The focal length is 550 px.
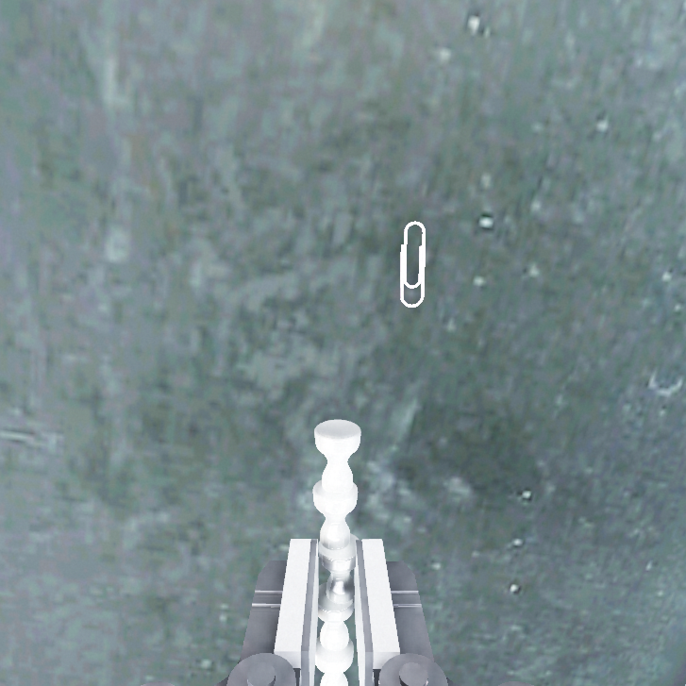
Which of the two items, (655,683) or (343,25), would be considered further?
(655,683)

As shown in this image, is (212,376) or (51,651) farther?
(51,651)

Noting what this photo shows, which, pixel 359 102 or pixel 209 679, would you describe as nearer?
pixel 359 102

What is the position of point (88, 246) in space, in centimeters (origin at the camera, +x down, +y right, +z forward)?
(-3.0, -8.0, 17.0)

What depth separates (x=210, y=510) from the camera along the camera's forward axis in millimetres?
198

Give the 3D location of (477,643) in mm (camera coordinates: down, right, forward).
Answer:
(121, 54, 220)

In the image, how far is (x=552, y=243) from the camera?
17.6cm

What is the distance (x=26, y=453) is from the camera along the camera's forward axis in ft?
0.620

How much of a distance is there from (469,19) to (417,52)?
0.66 inches

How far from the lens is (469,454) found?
0.196 meters

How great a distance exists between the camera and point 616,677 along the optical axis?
22.7 cm

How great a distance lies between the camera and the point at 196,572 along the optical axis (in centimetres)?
20.5

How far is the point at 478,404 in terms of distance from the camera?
19.0cm

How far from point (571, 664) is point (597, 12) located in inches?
9.33

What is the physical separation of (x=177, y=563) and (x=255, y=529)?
0.033m

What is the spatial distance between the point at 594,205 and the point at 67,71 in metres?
0.163

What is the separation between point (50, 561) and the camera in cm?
20.2
